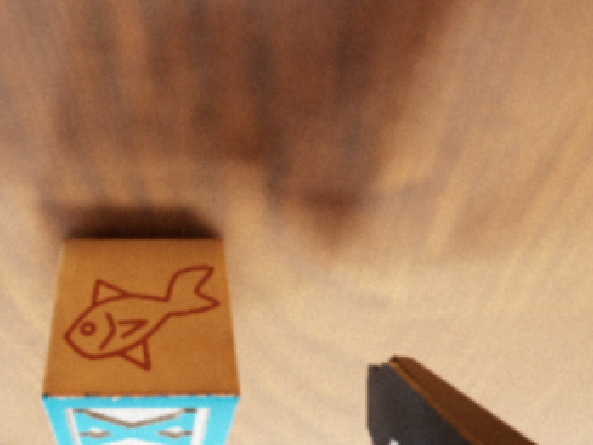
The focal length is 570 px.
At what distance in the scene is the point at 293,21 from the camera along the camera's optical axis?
72 mm

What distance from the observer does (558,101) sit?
92mm

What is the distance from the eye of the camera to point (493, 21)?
7.9cm

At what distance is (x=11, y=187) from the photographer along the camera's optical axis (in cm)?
8.4

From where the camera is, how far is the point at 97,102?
7.5cm

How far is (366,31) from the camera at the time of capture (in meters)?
0.076

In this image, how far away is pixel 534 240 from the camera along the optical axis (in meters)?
0.120

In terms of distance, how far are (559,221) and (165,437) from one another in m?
0.080

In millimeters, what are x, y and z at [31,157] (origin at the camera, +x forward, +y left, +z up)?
(80, 42, 10)

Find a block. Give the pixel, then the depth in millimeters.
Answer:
(107, 352), 83 millimeters

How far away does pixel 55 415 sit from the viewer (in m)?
0.081

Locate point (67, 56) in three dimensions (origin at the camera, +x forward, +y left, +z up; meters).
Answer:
(0.069, 0.031, 0.022)
